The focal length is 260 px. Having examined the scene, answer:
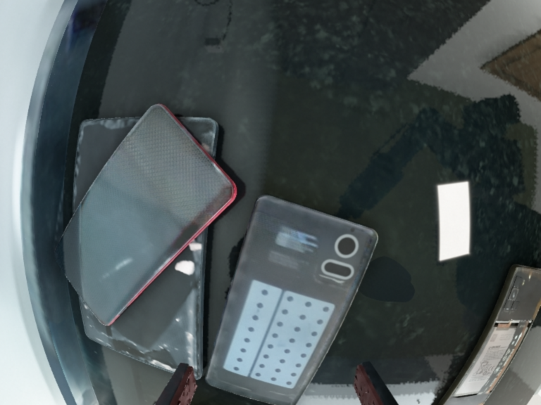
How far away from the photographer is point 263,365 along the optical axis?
160mm

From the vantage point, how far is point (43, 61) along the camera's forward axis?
124 millimetres

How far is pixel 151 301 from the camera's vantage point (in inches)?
6.09

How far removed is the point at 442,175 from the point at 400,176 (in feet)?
0.105

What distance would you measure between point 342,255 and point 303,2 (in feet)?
0.561

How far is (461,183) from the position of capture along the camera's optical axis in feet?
0.452

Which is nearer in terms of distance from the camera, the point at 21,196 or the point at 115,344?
the point at 21,196

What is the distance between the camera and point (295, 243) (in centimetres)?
15.0

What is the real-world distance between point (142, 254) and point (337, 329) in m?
0.134

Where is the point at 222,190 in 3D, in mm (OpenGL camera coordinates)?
(-26, 6, -136)

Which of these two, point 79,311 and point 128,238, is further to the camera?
point 79,311

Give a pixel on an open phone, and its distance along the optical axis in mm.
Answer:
[519, 305], 130 mm

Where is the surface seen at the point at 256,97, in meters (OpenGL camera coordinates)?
(-0.009, 0.064, -0.146)

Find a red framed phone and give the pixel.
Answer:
[130,200]

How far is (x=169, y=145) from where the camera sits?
13.7 centimetres

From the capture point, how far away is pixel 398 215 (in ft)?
0.473

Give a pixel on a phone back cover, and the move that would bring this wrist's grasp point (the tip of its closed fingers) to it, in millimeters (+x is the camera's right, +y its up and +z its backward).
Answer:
[331,257], offset (34, 62, -36)

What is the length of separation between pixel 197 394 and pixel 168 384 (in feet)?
0.368

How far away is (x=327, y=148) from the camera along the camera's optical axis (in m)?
0.145
